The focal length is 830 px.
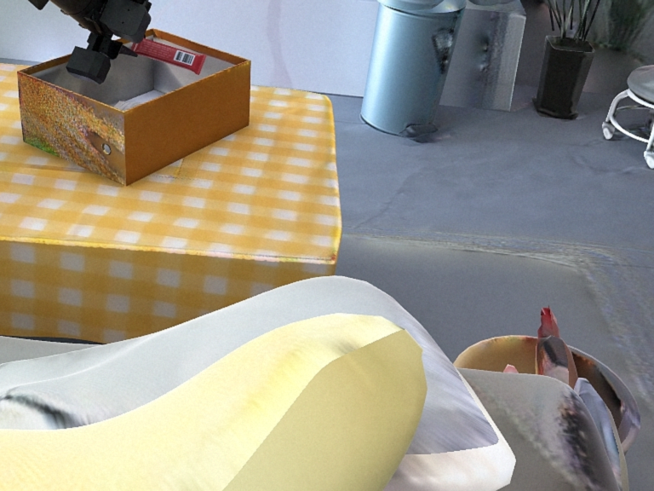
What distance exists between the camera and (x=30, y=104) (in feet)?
3.905

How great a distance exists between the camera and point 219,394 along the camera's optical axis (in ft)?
1.580

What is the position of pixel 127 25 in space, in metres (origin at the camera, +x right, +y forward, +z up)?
(-0.280, 1.163, 0.308)

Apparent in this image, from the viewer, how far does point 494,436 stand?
0.542m

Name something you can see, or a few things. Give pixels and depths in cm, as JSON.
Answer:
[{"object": "red snack packet", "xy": [186, 56], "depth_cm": 127.3}]

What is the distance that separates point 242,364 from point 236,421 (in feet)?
0.164

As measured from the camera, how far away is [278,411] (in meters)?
0.458

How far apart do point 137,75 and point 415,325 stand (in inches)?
34.47

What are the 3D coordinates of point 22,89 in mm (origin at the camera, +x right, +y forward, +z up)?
(-436, 1186, 223)

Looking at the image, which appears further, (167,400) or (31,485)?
(167,400)

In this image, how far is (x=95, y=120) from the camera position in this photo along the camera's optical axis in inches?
44.51

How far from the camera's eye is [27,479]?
464 millimetres

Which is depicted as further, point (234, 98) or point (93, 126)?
point (234, 98)

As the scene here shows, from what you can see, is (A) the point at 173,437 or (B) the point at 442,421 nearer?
(A) the point at 173,437

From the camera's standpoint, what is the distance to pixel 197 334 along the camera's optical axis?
684mm

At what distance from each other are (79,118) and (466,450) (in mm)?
813

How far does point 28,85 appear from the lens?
117.6 cm

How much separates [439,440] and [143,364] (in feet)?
0.830
